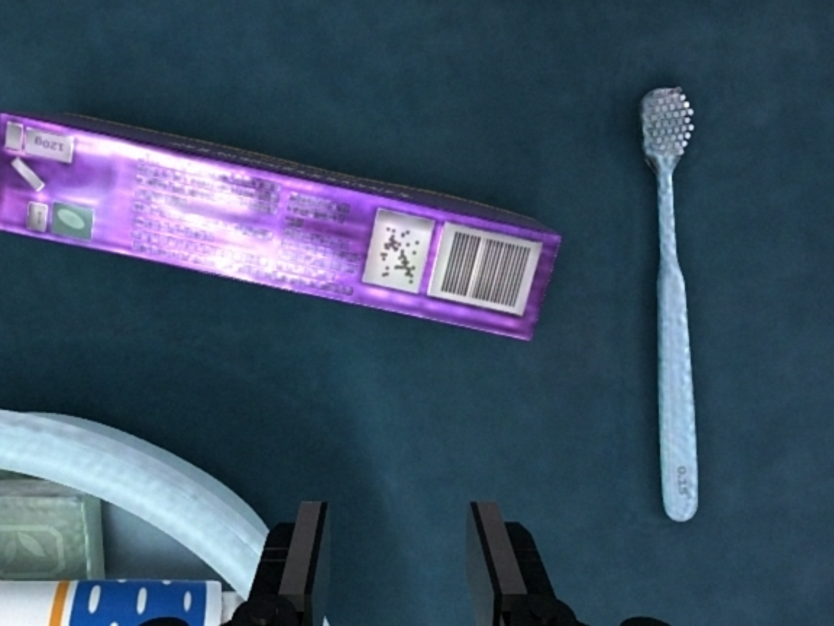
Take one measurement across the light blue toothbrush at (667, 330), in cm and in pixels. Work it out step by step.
Actual span ≈ 18.1 cm
Endpoints: (665, 88), (670, 518)
Span in the image = √((670 - 665)² + (518 - 88)²) = 430 px
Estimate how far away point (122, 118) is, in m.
0.27
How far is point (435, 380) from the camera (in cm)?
29.3
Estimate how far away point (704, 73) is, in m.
0.26
